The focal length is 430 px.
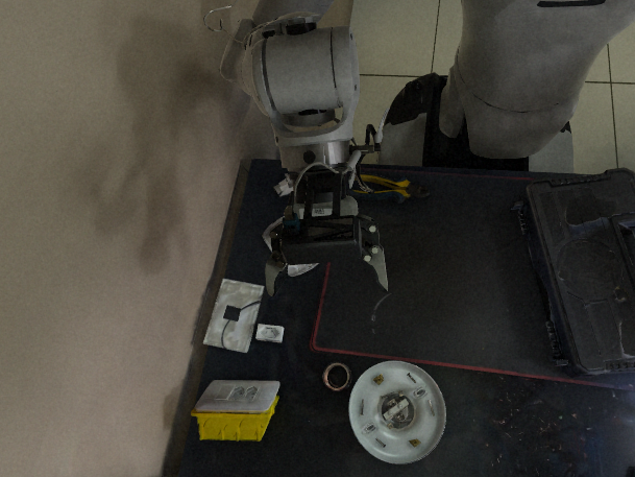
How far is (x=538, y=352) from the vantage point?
26.14 inches

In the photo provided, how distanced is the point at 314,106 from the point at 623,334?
534 millimetres

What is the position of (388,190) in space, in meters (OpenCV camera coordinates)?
(0.131, -0.089, 0.797)

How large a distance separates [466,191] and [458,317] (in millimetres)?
238

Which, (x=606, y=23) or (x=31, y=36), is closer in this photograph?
(x=31, y=36)

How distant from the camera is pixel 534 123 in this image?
29.61 inches

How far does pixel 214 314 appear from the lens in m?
0.777

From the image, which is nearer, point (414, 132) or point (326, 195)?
point (326, 195)

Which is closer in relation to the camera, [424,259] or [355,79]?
[355,79]

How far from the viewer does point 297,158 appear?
432 mm

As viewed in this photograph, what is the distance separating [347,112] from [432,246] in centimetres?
39.8

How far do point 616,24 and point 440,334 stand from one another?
0.487m

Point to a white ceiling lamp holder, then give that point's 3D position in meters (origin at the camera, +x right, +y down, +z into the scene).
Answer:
(397, 380), at (0.122, 0.215, 0.652)

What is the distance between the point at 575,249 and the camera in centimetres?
65.6

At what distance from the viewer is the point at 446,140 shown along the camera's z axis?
5.045 ft

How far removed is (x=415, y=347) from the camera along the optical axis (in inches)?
27.52

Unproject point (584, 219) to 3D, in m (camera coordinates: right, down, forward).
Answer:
(0.421, -0.030, 0.671)

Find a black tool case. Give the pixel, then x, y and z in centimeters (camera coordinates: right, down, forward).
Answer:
(581,311), at (38.5, 10.6, 61.9)

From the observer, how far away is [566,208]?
68.4 cm

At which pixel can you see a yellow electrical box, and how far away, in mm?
(226, 399), 668 mm
